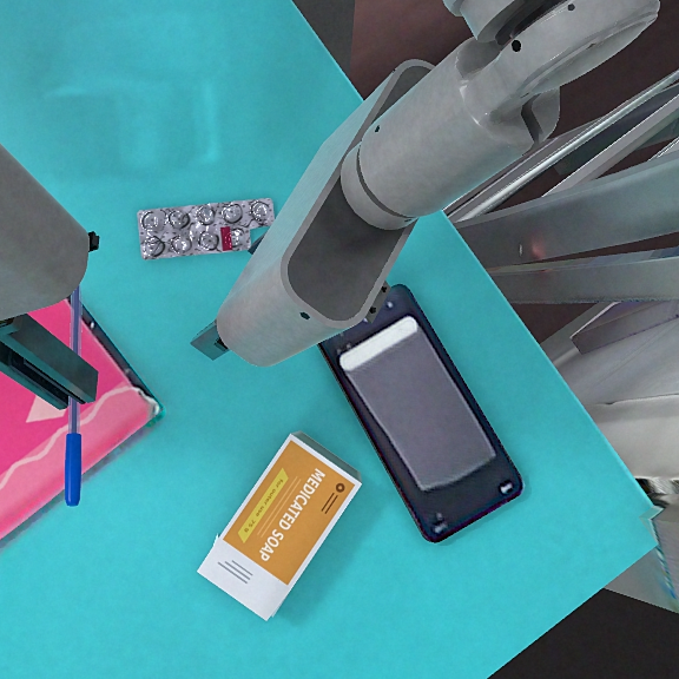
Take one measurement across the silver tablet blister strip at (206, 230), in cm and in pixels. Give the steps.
Actual size ≈ 3.5 cm
Endpoints: (204, 204), (209, 253)
Apparent size = √((209 − 204)² + (253 − 204)²) = 49 px
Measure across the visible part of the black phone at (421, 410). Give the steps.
Actual size ≈ 7.9 cm
Endpoints: (370, 441), (466, 384)
Apparent size = √((466 − 370)² + (441 − 384)²) = 112 px
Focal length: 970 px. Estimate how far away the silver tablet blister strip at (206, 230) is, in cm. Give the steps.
Depth = focal length × actual size ÷ apparent size = 970 × 3.5 ÷ 49 = 69.3 cm
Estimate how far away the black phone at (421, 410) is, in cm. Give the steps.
Depth = focal length × actual size ÷ apparent size = 970 × 7.9 ÷ 112 = 68.4 cm
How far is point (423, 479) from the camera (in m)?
0.669
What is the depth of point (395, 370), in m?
0.676
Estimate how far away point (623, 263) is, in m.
0.694
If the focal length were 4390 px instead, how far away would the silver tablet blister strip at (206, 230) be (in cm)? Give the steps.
Depth = focal length × actual size ÷ apparent size = 4390 × 3.5 ÷ 49 = 313.6 cm
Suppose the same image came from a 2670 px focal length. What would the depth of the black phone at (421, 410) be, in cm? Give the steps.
Depth = focal length × actual size ÷ apparent size = 2670 × 7.9 ÷ 112 = 188.3 cm
